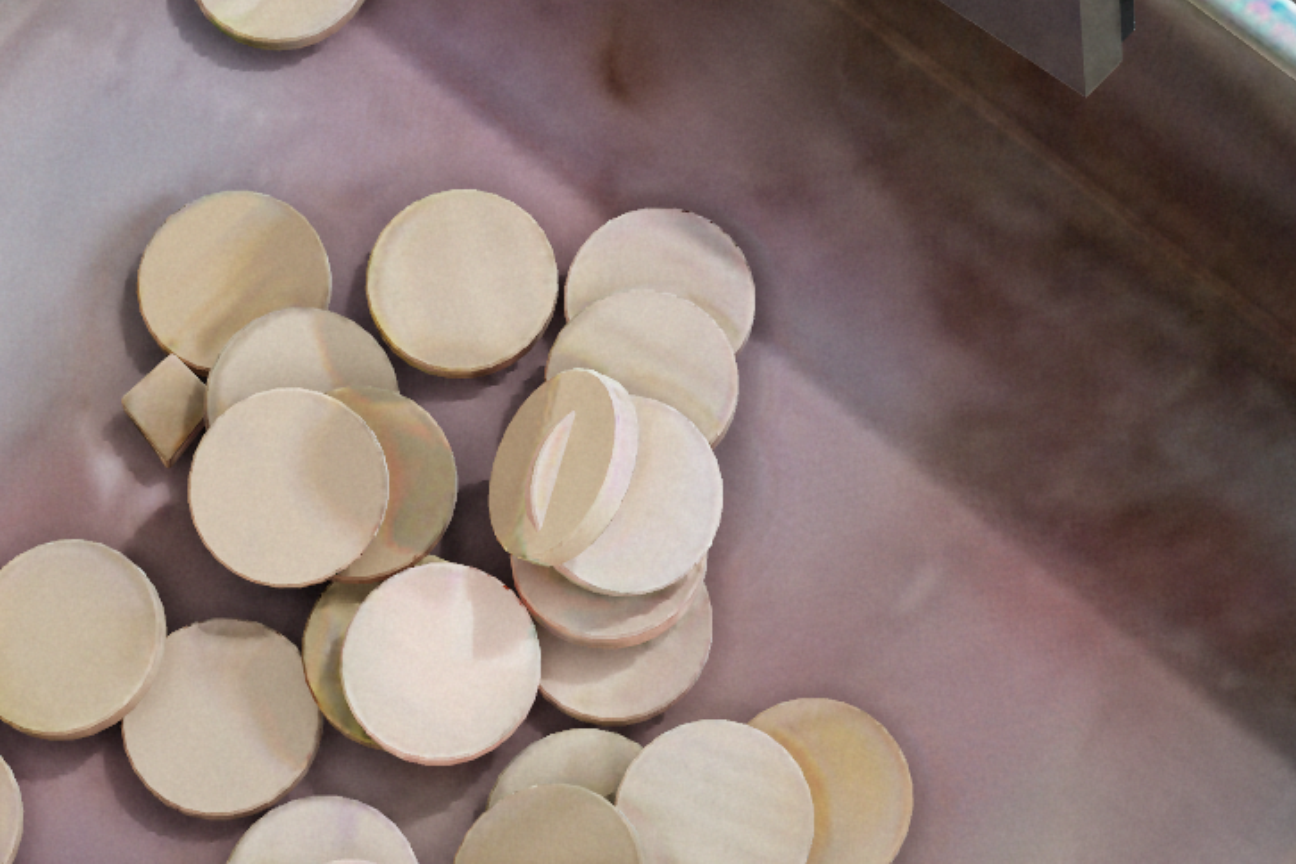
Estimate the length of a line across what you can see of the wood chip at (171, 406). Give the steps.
Physical size ≈ 1.4 cm
Opposite edges: (142, 436), (199, 379)
Size in the image = √((199 - 142)² + (436 - 379)²) = 81 px
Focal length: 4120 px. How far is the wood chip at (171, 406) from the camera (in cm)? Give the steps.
Distance = focal length · physical size / size in the image = 4120 · 1.4 / 81 = 71.2 cm
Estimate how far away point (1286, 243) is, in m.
0.744
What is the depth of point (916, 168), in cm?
76.9
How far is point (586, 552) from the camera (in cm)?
71.7
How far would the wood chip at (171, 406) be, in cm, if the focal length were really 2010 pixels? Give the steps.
Distance = focal length · physical size / size in the image = 2010 · 1.4 / 81 = 34.7 cm
